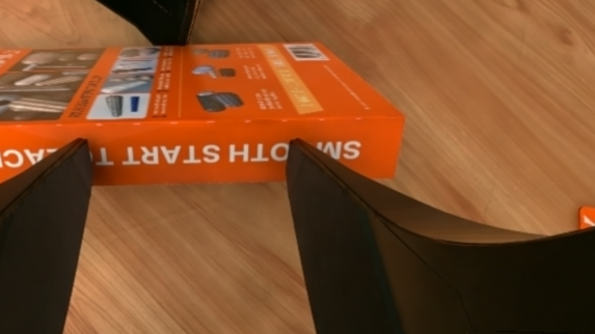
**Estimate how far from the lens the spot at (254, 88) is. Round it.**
7in

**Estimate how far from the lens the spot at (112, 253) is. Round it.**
9in

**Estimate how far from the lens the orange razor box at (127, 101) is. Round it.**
6in

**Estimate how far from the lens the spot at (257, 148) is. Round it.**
6in

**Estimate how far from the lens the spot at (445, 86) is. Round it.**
11in

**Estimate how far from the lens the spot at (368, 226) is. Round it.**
4in

